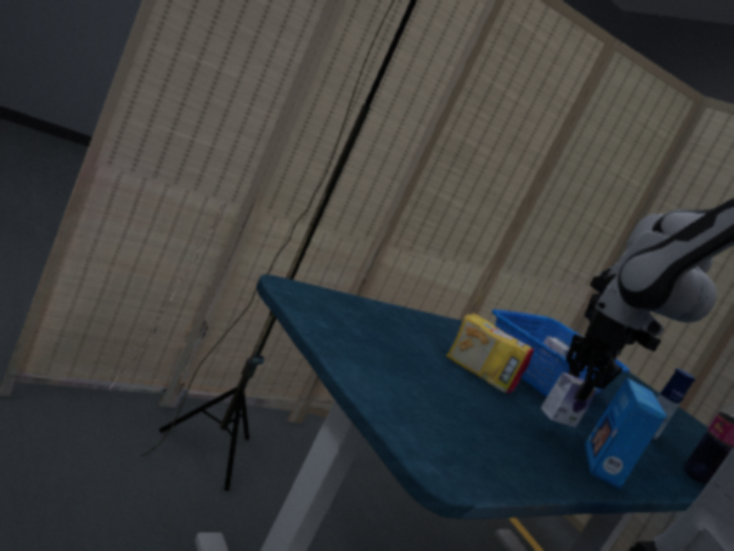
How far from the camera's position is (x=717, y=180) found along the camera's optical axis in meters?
2.237

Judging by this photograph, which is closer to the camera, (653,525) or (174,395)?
(174,395)

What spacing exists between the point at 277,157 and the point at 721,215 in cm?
122.5

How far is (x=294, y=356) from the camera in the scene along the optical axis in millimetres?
2183

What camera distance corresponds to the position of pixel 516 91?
2.072m

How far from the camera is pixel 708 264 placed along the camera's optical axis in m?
1.352

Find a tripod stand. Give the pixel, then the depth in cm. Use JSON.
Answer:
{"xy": [257, 359], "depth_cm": 183.8}

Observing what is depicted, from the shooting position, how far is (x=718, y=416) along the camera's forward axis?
4.433ft

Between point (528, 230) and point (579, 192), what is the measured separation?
9.36 inches

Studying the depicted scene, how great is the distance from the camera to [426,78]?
193.5cm

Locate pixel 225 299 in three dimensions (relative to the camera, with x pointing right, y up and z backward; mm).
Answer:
(-448, -75, -1972)

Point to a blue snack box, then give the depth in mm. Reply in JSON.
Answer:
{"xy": [622, 429], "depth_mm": 1118}

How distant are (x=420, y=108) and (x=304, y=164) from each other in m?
0.417

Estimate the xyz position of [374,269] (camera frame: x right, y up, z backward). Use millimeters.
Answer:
(27, 22, -2160)

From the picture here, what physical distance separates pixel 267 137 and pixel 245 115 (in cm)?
9.2

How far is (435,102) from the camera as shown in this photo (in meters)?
1.985

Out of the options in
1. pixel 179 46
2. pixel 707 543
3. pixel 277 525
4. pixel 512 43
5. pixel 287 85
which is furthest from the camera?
pixel 512 43

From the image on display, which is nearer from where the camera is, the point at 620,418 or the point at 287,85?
the point at 620,418

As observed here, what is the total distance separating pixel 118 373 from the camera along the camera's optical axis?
1.906 meters
